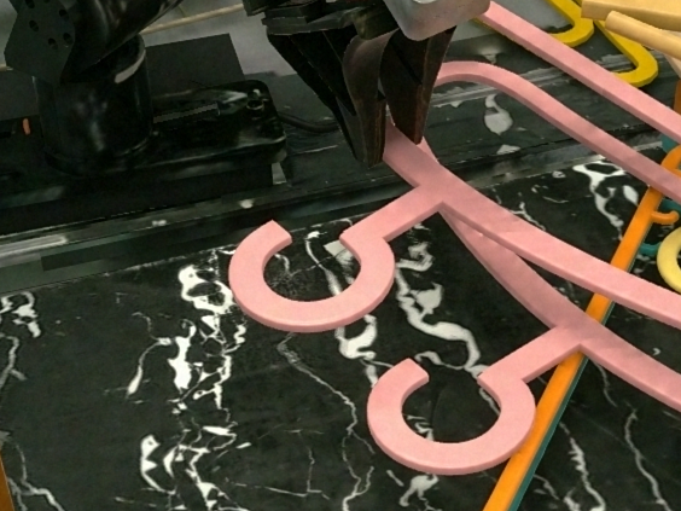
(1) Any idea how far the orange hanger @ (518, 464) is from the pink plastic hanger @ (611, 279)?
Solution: Looks like 3.4 inches.
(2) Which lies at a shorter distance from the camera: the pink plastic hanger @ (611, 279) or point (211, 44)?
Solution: The pink plastic hanger @ (611, 279) is nearer the lens.
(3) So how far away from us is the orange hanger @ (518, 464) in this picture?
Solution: Roughly 27.4 inches from the viewpoint.
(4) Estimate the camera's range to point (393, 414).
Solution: Depth: 28.1 inches.
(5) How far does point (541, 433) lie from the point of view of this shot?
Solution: Somewhere near 27.9 inches.
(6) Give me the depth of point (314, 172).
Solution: Maybe 37.3 inches.
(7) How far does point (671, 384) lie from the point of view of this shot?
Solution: Somewhere near 28.2 inches.
